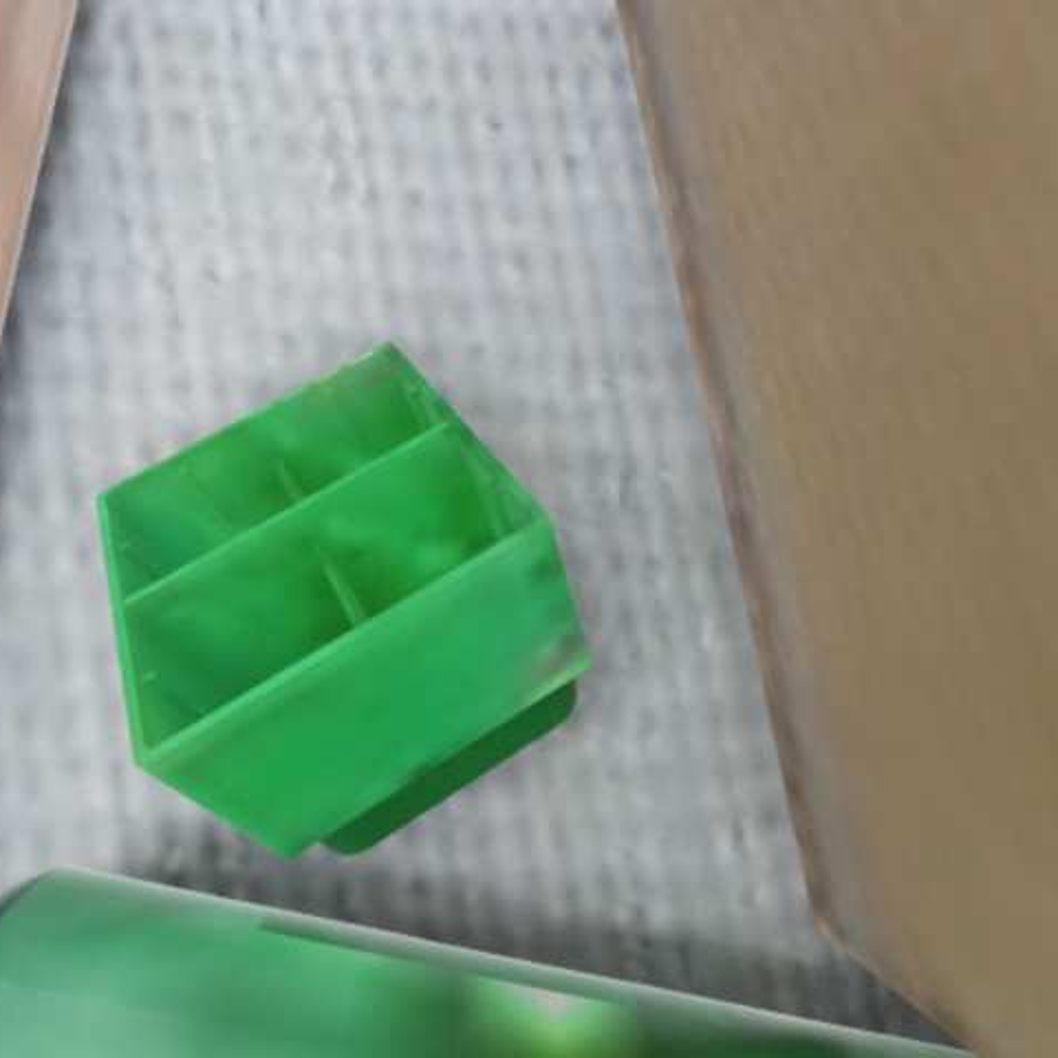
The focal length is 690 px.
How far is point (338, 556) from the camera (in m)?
0.121
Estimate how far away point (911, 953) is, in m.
0.126
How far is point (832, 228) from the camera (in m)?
0.112
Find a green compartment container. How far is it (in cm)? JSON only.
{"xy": [393, 635], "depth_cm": 9.4}
